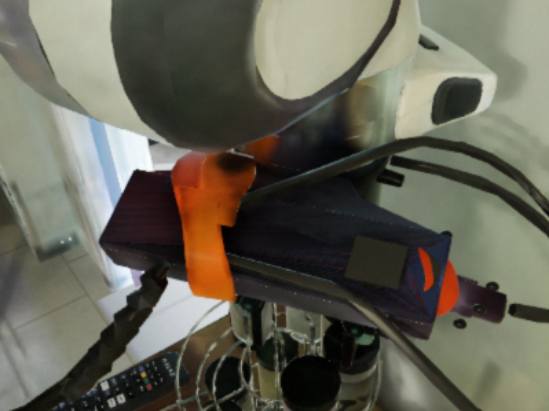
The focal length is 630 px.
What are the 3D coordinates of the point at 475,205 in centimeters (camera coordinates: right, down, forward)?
(15.2, 0.0, 46.7)

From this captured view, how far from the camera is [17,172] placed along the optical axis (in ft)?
6.11

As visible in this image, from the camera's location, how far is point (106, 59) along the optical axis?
0.15m

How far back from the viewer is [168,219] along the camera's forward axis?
0.26 meters

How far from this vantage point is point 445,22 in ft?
1.39

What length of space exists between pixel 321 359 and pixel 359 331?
0.331 ft

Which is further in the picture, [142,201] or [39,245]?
[39,245]

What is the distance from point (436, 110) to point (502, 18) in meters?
0.13

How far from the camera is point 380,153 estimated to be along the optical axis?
0.899 feet

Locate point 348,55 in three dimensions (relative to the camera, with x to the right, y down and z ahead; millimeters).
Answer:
(22, -44, 187)

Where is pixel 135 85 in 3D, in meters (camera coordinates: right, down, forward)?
(-0.032, -0.028, 0.153)

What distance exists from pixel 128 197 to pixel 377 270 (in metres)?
0.11

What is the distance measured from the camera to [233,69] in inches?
6.06

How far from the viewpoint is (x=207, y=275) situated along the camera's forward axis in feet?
0.78

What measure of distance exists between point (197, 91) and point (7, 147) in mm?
1798

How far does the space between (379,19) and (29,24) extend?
0.10 meters

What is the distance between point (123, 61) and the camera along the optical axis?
0.15 meters

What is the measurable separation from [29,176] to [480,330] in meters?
1.64

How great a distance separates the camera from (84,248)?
213.3 centimetres
